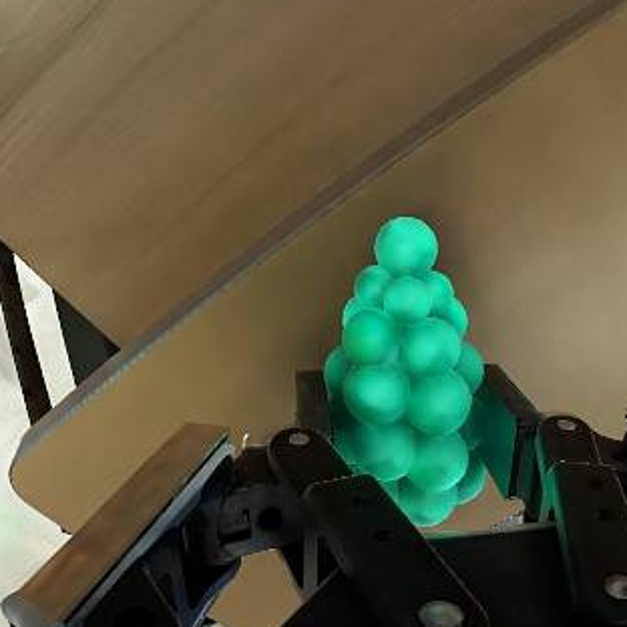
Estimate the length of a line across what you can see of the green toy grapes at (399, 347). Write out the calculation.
Physical span ~ 7.1 cm
Endpoints: (381, 227), (427, 526)
Span in pixels = sqrt((427 - 381)**2 + (526 - 227)**2) = 303 px
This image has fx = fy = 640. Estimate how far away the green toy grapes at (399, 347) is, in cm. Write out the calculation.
Distance from the camera = focal length * physical span / span in pixels = 640 * 7.1 / 303 = 15.0 cm
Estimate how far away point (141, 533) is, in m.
0.089
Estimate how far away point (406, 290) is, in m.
0.135
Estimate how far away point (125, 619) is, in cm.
7.9
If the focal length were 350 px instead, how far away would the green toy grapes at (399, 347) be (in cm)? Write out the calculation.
Distance from the camera = focal length * physical span / span in pixels = 350 * 7.1 / 303 = 8.2 cm
